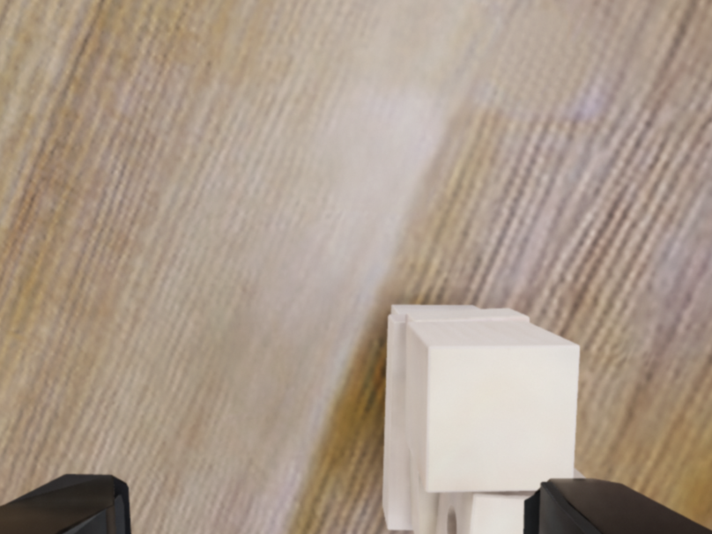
I need to know which is nearer the camera, the plain wooden cube located at (x=470, y=374) or pixel (x=117, y=174).
Answer:
plain wooden cube located at (x=470, y=374)
Depth of pixel (x=29, y=92) from the viewer? Give it in cm.
Answer:
19.3
distance camera pixel (x=367, y=209)
Give it in cm.
Answer:
19.9
I want to know how far pixel (x=337, y=250) is from the camera. Give it in cm.
Answer:
20.0
How far is the plain wooden cube located at (x=470, y=374) away from pixel (x=435, y=273)? Give it in cm.
Answer:
9.3
Depth to pixel (x=435, y=273), please. Give it in cm.
Answer:
20.1
What's the spatial distance between pixel (x=117, y=174) and pixel (x=367, y=209)? Give it in cm.
Answer:
8.6
What's the camera depth reading for pixel (x=441, y=214)? Give it in cm.
Answer:
20.0
